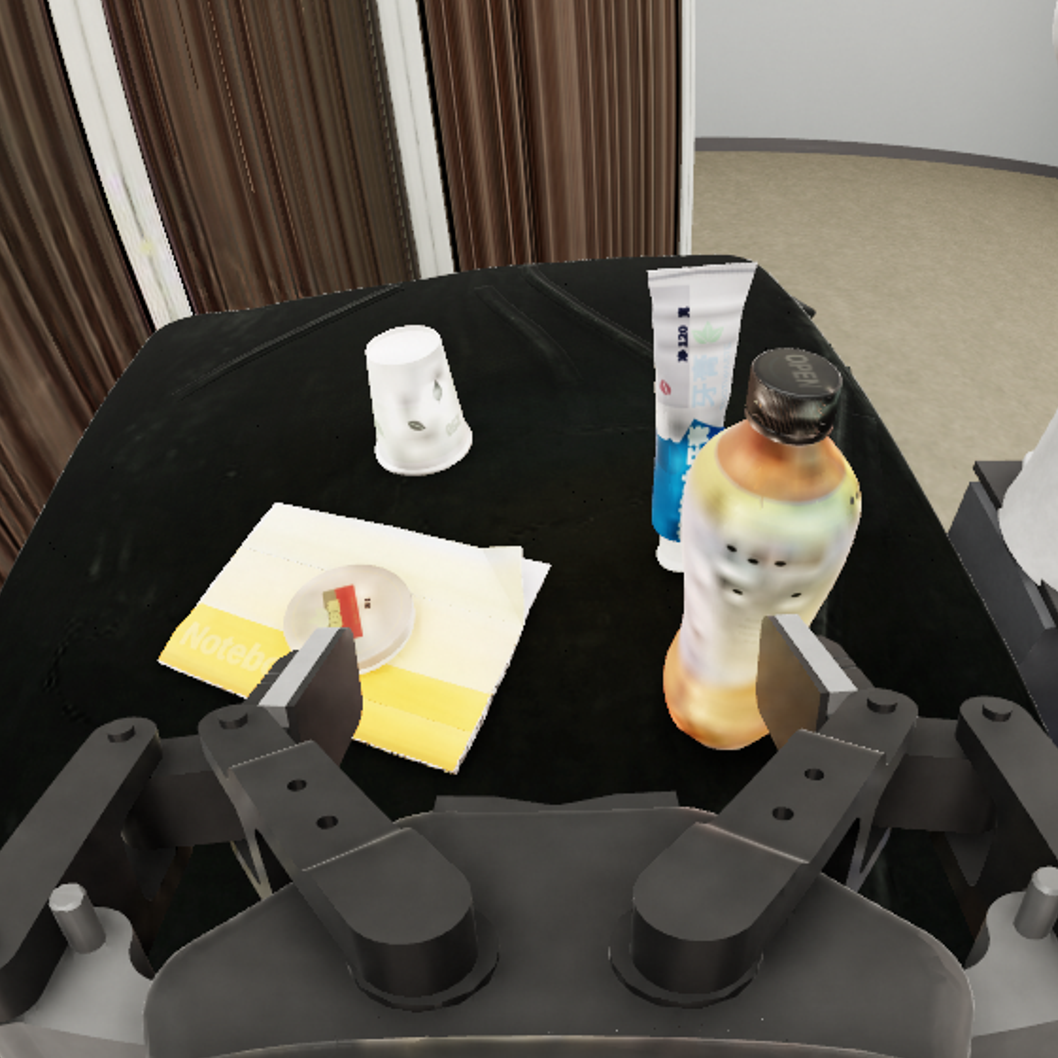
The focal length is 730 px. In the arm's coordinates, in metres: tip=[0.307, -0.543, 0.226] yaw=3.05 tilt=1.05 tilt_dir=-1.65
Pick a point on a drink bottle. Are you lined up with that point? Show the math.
Drink bottle: at (735, 499)
Spot straight below the gripper: (576, 906)
Error right in the image ≈ 0.060 m
Error up in the image ≈ 0.086 m
Image right, in the arm's axes = (cos(yaw), sin(yaw)) = (cos(3.05), sin(3.05)) = (-0.996, 0.091)
Image up, in the arm's axes = (-sin(yaw), cos(yaw)) = (-0.091, -0.996)
Move = error right × image right + error up × image up = 0.060 × (-0.996, 0.091) + 0.086 × (-0.091, -0.996) = (-0.068, -0.080) m
New position = tip + move = (0.307, -0.543) + (-0.068, -0.080) = (0.239, -0.623) m
Distance to move = √((-0.068)² + (-0.080)²) = 0.105 m
Lined up (within 0.02 m)? 0.105 ≥ 0.02, so no
